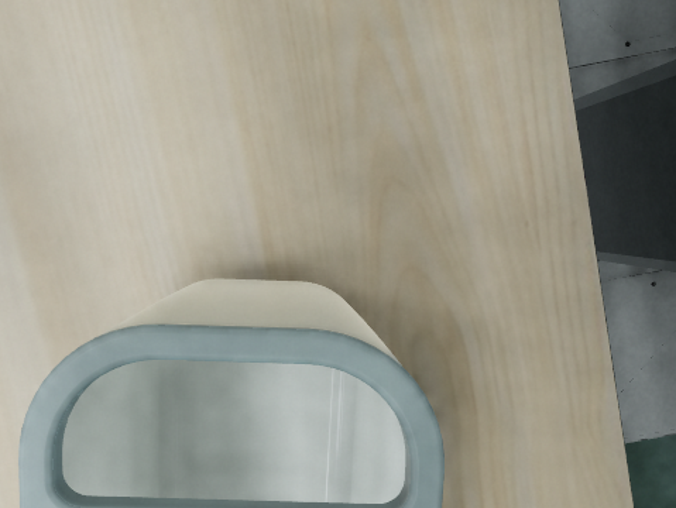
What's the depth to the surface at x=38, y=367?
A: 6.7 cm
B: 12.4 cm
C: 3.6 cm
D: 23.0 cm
D

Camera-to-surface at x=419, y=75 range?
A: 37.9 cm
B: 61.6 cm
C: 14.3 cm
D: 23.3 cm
D

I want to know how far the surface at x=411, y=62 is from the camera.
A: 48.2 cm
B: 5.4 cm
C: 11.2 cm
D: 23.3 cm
D

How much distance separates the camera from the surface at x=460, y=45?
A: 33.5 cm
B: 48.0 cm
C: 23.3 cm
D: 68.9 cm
C

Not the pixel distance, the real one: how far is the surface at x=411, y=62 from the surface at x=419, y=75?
0.5 cm.

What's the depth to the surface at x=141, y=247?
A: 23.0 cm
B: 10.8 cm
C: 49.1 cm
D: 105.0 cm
A

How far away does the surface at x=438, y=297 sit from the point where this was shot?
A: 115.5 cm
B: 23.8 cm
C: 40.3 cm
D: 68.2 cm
B

